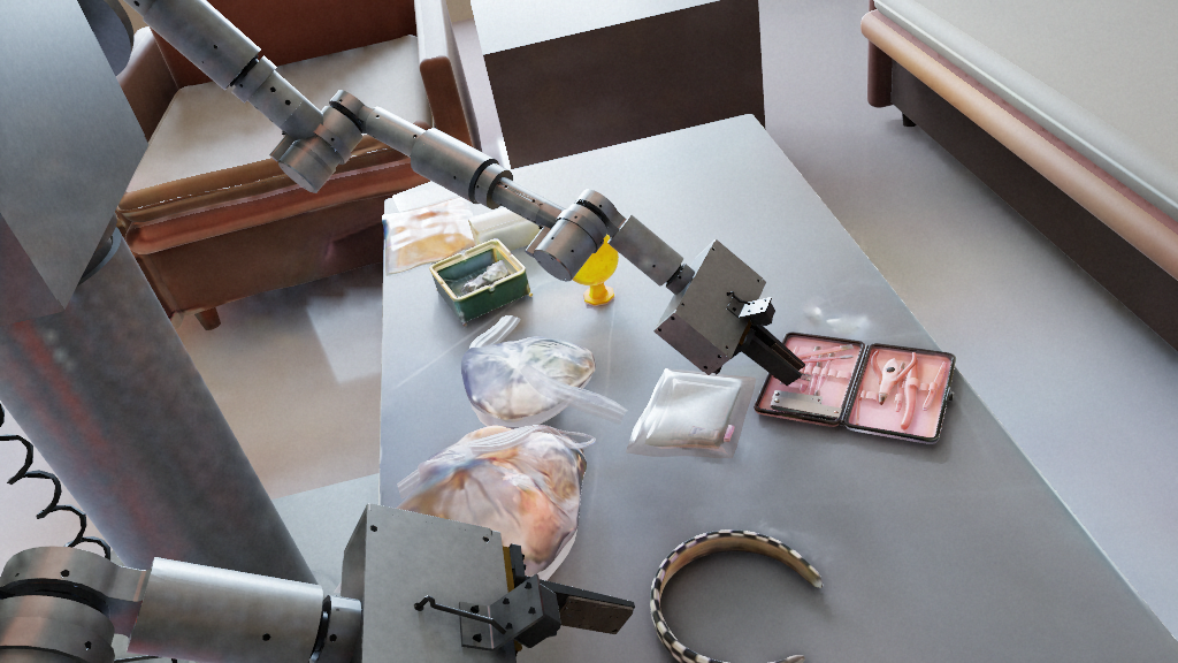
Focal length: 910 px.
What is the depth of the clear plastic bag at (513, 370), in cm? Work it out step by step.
True size ≈ 16.9 cm
Edges: (461, 372), (594, 369)
Apparent size = √((594 - 461)² + (372 - 369)²) = 133 px
Distance from the camera = focal length · true size / apparent size = 910 · 16.9 / 133 = 115.6 cm
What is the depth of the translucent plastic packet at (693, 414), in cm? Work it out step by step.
True size ≈ 12.2 cm
Edges: (644, 410), (744, 420)
Apparent size = √((744 - 644)² + (420 - 410)²) = 100 px
Distance from the camera = focal length · true size / apparent size = 910 · 12.2 / 100 = 111.0 cm
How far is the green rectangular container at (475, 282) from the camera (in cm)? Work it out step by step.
True size ≈ 12.6 cm
Edges: (442, 297), (521, 263)
Apparent size = √((521 - 442)² + (297 - 263)²) = 86 px
Distance from the camera = focal length · true size / apparent size = 910 · 12.6 / 86 = 133.3 cm
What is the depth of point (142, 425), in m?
0.833
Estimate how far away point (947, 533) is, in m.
0.900
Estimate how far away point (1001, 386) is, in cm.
166.7
